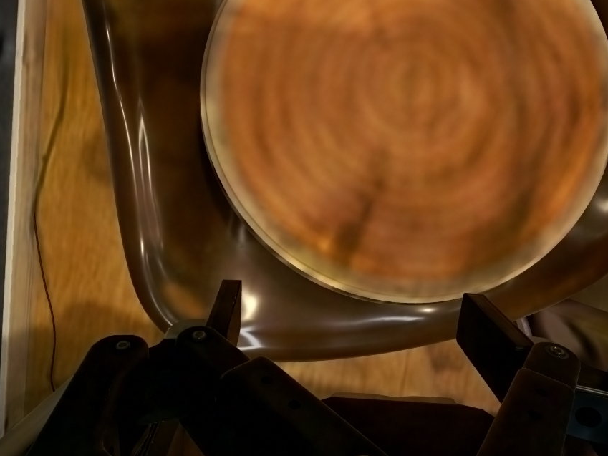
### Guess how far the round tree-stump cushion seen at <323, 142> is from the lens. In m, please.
The camera is 0.313 metres from the round tree-stump cushion seen at <323, 142>.

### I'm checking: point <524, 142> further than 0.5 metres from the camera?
no

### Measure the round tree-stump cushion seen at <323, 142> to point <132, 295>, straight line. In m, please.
I get 0.701 metres.

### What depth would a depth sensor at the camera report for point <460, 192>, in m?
Around 0.314 metres.

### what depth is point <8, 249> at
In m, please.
0.774 metres, roughly.

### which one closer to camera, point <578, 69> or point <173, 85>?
Point <578, 69> is in front.

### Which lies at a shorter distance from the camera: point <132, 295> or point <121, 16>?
The closer one is point <121, 16>.

